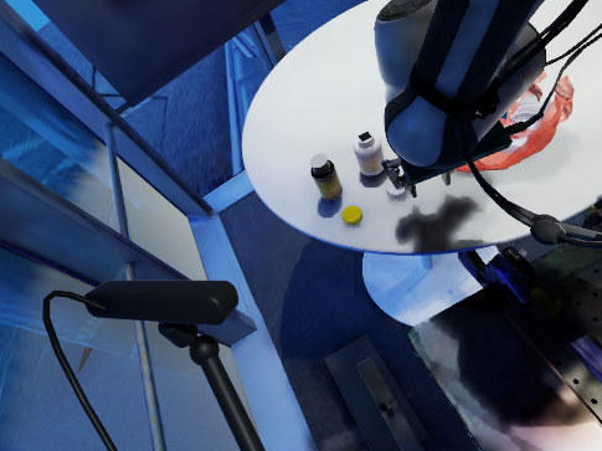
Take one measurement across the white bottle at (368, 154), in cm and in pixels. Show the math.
Real size ≈ 9.8 cm
Edge pixels: (364, 130), (373, 175)
Size in pixels = sqrt((373 - 364)^2 + (175 - 130)^2) = 46 px
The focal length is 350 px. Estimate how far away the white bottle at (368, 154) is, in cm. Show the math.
Distance = focal length * real size / size in pixels = 350 * 9.8 / 46 = 74.6 cm
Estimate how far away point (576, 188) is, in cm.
58.4
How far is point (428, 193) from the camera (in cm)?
68.5
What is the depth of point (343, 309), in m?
1.72
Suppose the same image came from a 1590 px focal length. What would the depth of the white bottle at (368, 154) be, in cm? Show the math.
Distance = focal length * real size / size in pixels = 1590 * 9.8 / 46 = 338.7 cm
